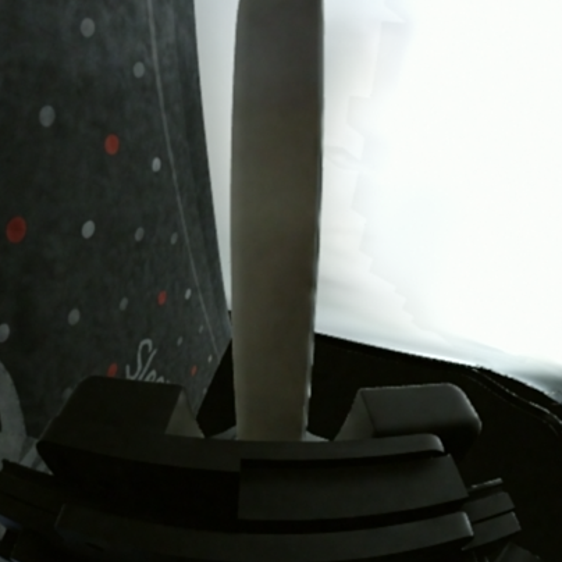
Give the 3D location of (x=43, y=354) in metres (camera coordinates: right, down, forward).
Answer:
(-0.118, 0.036, 0.131)

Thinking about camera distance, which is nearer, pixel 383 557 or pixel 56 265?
pixel 383 557

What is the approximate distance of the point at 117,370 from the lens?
0.204 metres

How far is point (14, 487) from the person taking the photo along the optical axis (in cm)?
3.0

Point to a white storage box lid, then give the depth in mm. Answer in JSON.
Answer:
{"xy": [285, 41], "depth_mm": 56}

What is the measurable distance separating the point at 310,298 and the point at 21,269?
4.92 inches

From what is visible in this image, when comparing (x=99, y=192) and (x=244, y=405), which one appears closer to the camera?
(x=244, y=405)

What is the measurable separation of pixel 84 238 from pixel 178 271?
0.377 ft

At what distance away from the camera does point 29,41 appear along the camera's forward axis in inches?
2.92

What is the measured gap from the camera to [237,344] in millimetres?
78

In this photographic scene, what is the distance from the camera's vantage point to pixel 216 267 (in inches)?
13.18

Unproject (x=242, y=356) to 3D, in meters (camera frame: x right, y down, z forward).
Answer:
(-0.009, 0.019, 0.079)

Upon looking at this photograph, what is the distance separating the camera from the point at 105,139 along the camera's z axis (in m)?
0.140

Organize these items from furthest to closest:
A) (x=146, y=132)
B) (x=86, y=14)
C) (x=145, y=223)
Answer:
(x=145, y=223), (x=146, y=132), (x=86, y=14)

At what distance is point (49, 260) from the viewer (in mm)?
125

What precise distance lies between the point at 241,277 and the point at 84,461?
0.162ft

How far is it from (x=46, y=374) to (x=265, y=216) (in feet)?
0.482

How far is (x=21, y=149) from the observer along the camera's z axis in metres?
0.094
